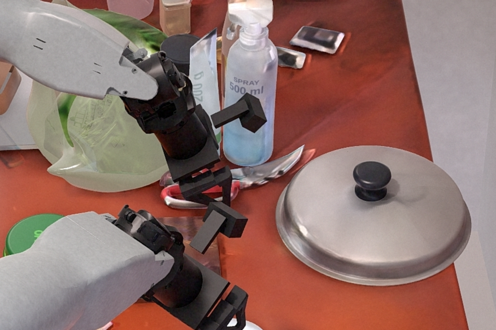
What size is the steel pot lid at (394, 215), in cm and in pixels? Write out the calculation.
True size: about 24.9 cm
Edges: (275, 215), (470, 215)
Apparent size = 470 - 275 = 195 px
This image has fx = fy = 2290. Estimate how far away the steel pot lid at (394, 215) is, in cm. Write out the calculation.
Distance from the camera = focal length * true size / apparent size = 2290 * 24.9 / 195 = 292.4 cm
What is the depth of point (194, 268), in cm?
254.2
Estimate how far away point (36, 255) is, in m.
2.278
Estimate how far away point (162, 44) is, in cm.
303.5
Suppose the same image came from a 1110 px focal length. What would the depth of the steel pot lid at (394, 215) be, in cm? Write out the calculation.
Distance from the camera = focal length * true size / apparent size = 1110 * 24.9 / 195 = 141.7 cm
